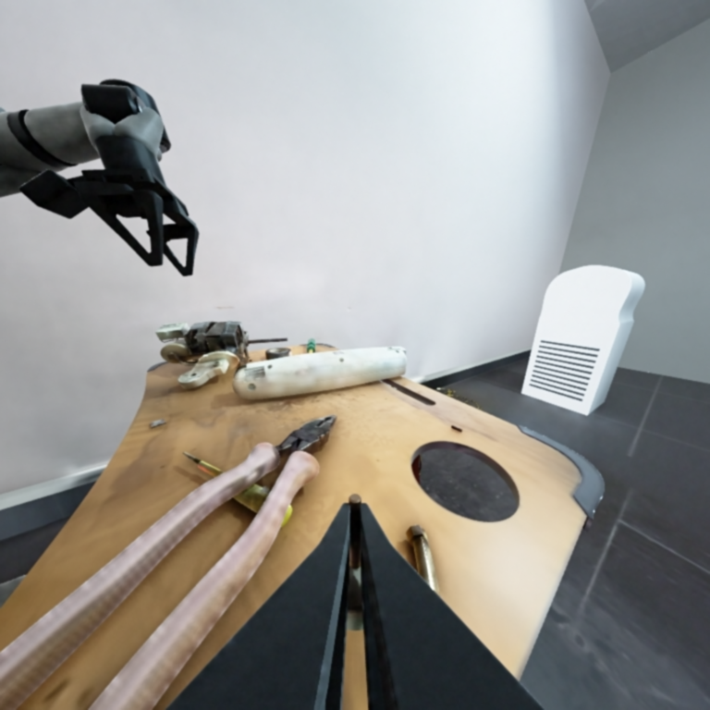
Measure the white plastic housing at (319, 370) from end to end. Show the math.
Real span ≈ 27.0 cm
Edge pixels: (232, 383), (406, 359)
Span in the image = √((406 - 232)² + (383 - 359)²) = 176 px
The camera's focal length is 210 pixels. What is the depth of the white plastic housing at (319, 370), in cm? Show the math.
Depth = focal length · real span / span in the image = 210 · 27.0 / 176 = 32.2 cm
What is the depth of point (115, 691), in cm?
6.0
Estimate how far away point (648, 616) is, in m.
0.453
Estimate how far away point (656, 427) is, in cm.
112.4
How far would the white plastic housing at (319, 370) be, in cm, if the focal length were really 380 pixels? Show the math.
Depth = focal length · real span / span in the image = 380 · 27.0 / 176 = 58.3 cm
